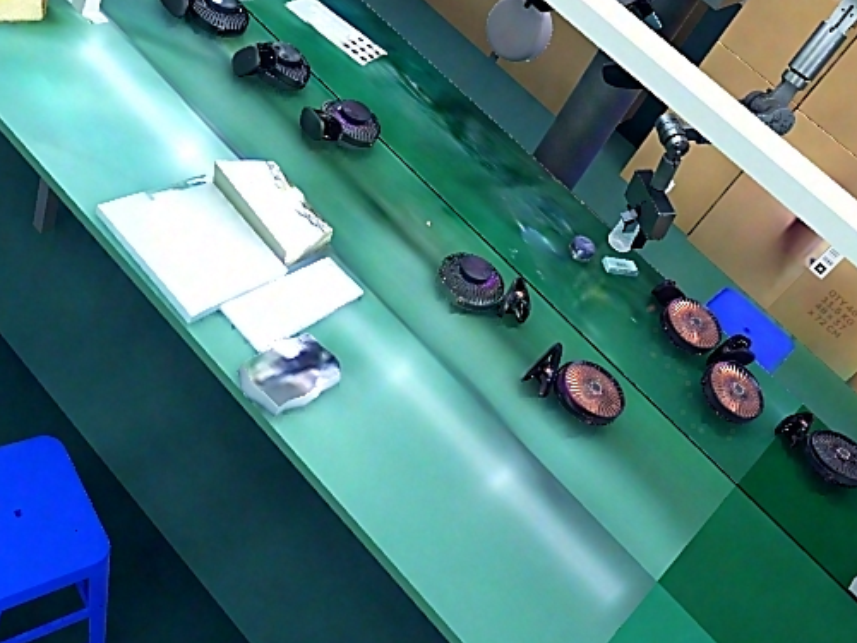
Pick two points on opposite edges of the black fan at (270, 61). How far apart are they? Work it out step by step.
True size ≈ 19.0 cm
Edge pixels: (236, 51), (310, 74)
Size in the image = √((310 - 236)² + (74 - 51)²) = 77 px
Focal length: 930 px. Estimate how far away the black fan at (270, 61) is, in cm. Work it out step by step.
Depth = focal length · true size / size in the image = 930 · 19.0 / 77 = 229.5 cm
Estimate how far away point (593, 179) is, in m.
4.04
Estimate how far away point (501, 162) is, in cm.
246.1
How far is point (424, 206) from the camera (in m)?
2.21
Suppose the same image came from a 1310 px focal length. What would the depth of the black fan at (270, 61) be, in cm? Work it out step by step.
Depth = focal length · true size / size in the image = 1310 · 19.0 / 77 = 323.2 cm
